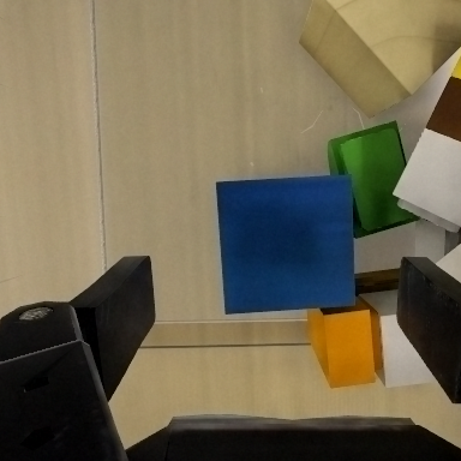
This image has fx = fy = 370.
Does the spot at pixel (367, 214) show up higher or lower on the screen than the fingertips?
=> higher
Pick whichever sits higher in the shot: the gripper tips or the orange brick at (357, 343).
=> the gripper tips
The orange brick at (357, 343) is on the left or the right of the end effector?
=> right
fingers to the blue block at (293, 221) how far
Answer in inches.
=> 1.2
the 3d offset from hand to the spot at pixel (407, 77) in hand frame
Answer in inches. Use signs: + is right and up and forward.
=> 2.0, 2.6, 1.4
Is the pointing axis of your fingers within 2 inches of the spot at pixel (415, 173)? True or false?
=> false
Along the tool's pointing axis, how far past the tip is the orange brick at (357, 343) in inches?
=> 1.0
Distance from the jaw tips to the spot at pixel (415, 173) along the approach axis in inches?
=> 1.4
